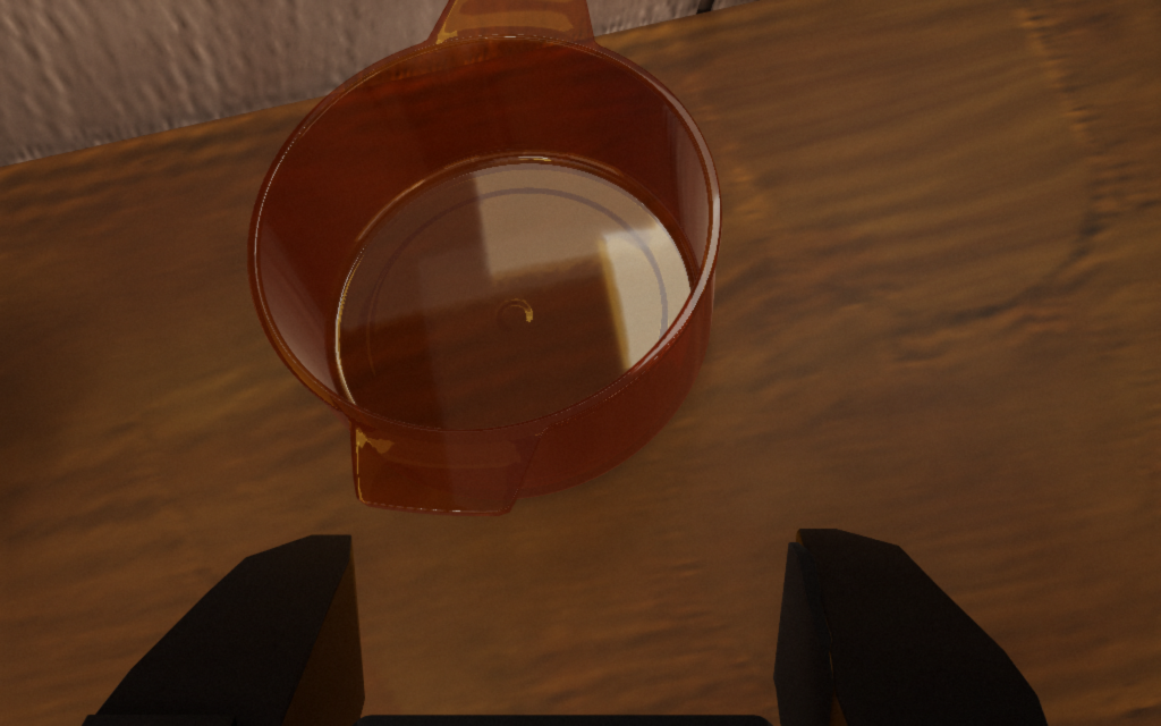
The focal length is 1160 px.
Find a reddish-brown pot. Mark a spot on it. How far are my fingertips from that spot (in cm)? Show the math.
Where the fingertips would meet: pixel (568, 590), depth ≈ 14.2 cm
Reddish-brown pot: pixel (486, 360), depth ≈ 23.4 cm
Ahead = object depth - fingertip depth = 23.4 - 14.2 = 9.2 cm
Right of the fingertips ≈ -1.7 cm
Down from the fingertips ≈ -2.8 cm
Distance = √(ahead² + right² + down²) = √(9.2² + (-1.7)² + (-2.8)²) = 9.8 cm
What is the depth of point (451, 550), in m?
0.22
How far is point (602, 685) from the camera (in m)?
0.21
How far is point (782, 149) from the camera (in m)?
0.25
